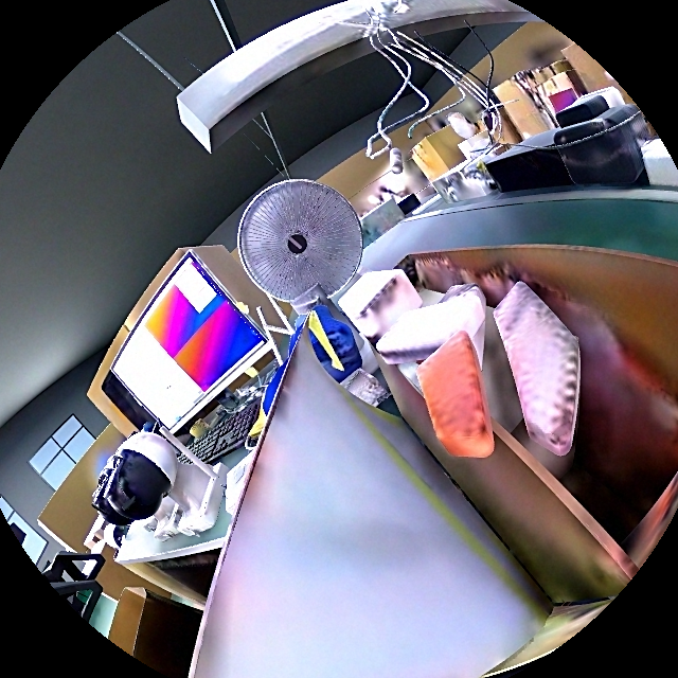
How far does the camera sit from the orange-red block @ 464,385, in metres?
0.071m
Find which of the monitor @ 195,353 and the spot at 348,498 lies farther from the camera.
the monitor @ 195,353
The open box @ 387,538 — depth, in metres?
0.053m
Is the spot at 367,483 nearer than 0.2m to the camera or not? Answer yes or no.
yes
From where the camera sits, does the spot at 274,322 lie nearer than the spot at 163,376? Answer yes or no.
no
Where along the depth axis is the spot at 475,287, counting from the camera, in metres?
0.136m
